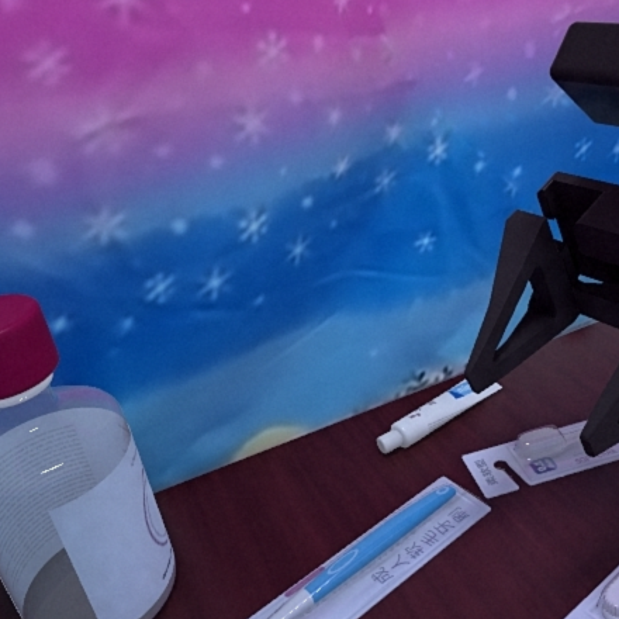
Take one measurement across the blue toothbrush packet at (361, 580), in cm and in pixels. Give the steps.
Physical size ≈ 3.3 cm
Opposite edges: (339, 551), (377, 601)
Size in the image = √((377 - 339)² + (601 - 551)²) = 63 px
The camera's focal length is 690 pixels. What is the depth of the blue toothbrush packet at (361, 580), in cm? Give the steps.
Depth = focal length · physical size / size in the image = 690 · 3.3 / 63 = 36.1 cm
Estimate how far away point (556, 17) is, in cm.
44.1
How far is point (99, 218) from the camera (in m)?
0.333
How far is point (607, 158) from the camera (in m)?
0.508
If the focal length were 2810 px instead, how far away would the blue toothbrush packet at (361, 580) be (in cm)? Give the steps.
Depth = focal length · physical size / size in the image = 2810 · 3.3 / 63 = 147.2 cm
